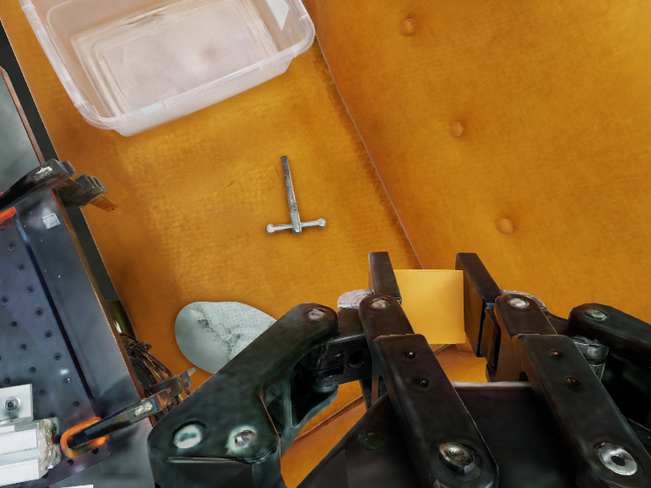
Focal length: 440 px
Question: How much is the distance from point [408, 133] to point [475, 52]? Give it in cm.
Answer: 15.8 cm

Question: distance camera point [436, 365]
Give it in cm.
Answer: 9.0 cm

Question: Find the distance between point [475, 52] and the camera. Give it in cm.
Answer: 63.4 cm

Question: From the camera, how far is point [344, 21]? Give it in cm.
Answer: 76.6 cm

